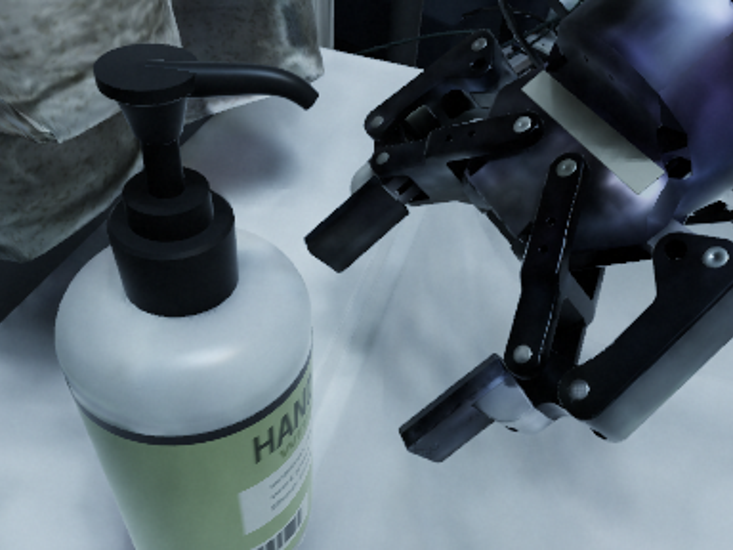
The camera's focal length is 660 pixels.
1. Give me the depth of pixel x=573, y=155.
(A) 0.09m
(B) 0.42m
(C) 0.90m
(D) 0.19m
(D) 0.19m
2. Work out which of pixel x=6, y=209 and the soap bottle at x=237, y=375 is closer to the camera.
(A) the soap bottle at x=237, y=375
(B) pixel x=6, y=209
(A) the soap bottle at x=237, y=375
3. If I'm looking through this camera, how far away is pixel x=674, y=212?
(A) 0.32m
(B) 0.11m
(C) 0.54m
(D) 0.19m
(D) 0.19m
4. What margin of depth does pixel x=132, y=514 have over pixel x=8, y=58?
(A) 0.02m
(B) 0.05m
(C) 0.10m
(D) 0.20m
(B) 0.05m
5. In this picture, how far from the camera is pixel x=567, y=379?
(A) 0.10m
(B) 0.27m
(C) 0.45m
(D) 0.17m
(D) 0.17m
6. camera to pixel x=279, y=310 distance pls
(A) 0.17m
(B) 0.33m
(A) 0.17m
